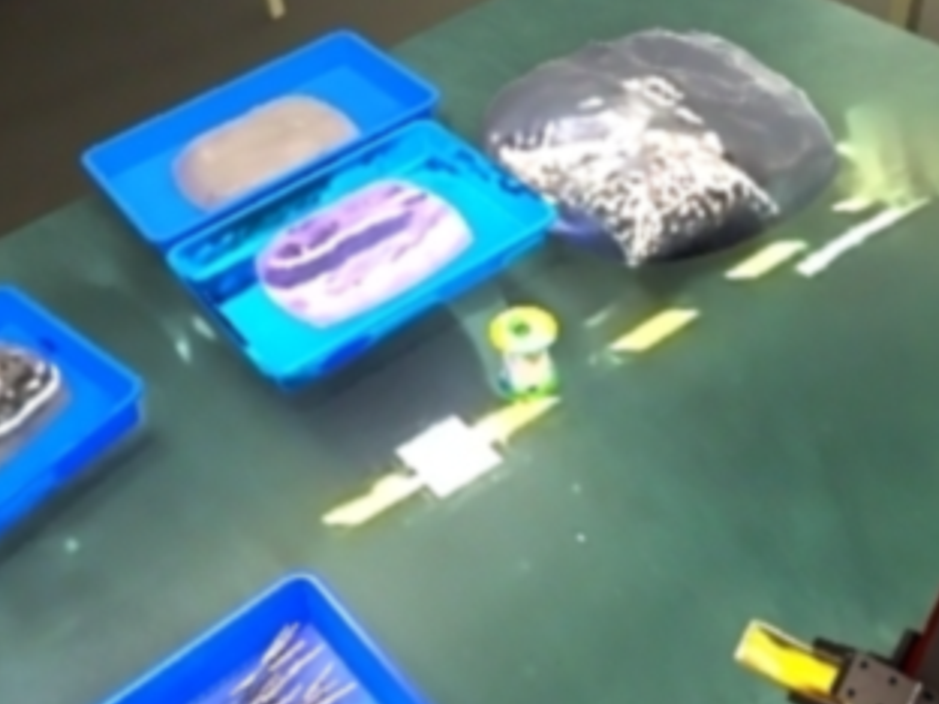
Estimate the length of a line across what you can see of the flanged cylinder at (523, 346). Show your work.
Physical size ≈ 10.5 cm
Opposite edges: (523, 307), (523, 403)
Size in pixels = 403 - 307 = 96 px
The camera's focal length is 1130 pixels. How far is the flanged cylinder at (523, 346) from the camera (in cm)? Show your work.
Distance = focal length × physical size / size in pixels = 1130 × 10.5 / 96 = 123.6 cm
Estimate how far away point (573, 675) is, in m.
0.995
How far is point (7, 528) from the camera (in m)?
1.214
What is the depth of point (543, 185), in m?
1.406
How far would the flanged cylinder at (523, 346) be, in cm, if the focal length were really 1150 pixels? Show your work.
Distance = focal length × physical size / size in pixels = 1150 × 10.5 / 96 = 125.8 cm
